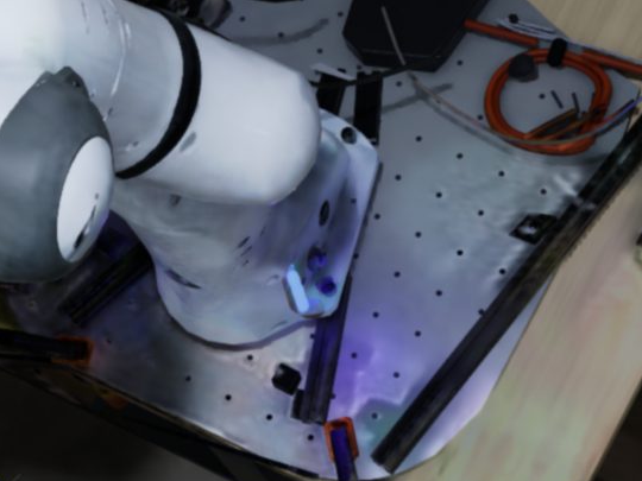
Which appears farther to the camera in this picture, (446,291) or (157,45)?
(446,291)

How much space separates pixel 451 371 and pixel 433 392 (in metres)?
0.023

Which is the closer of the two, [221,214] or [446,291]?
[221,214]

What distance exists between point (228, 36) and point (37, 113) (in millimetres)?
791

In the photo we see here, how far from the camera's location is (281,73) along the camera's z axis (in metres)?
1.356

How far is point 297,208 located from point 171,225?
0.539 ft

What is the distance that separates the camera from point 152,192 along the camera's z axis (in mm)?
1474

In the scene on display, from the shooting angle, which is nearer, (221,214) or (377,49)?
(221,214)

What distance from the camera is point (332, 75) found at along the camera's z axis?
1.779m

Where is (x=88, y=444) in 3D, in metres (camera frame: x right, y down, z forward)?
(-0.186, 0.164, 1.624)

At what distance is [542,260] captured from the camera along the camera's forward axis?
168.8 cm

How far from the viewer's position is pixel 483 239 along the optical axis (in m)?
1.719

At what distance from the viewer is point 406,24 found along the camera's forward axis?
1.765 m

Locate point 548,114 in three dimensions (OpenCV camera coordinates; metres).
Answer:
(0.196, -0.108, 1.749)

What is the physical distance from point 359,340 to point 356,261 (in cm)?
7.0

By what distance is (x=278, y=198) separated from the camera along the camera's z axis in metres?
1.377

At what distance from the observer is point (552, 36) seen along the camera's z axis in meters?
1.762

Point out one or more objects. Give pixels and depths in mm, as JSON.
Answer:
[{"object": "orange cord", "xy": [585, 64], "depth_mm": 1745}]
